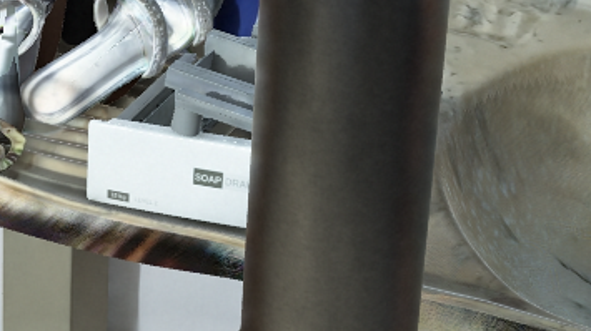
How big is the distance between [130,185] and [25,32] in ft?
0.78

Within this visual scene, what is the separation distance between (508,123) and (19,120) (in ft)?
1.47

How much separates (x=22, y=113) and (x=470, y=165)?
405mm

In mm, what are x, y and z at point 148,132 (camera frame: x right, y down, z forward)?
(-126, -29, 2860)

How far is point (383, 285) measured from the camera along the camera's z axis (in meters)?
2.48

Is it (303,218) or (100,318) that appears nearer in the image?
(303,218)

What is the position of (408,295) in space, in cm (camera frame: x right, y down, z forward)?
(8.5, 9.7, 250.5)

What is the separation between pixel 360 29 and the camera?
2.33 m

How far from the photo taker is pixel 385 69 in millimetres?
2354

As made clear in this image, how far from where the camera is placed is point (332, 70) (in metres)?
2.35

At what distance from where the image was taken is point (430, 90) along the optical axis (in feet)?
7.87

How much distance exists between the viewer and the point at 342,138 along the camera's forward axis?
93.91 inches

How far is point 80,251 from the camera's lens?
3.43m

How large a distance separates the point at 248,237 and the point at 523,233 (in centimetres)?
60.3

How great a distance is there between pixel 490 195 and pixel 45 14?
438 mm

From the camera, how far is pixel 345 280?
246.1cm

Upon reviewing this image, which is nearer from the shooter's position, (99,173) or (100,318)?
(99,173)

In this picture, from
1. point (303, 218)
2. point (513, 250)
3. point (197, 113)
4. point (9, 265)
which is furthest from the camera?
point (9, 265)

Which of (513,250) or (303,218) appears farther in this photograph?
(513,250)

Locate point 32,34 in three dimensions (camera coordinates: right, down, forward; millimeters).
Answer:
(-238, -119, 3018)

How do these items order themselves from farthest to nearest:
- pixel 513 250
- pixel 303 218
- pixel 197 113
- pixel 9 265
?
pixel 9 265
pixel 513 250
pixel 197 113
pixel 303 218

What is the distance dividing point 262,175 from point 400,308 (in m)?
0.15

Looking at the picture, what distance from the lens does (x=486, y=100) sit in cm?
302.4
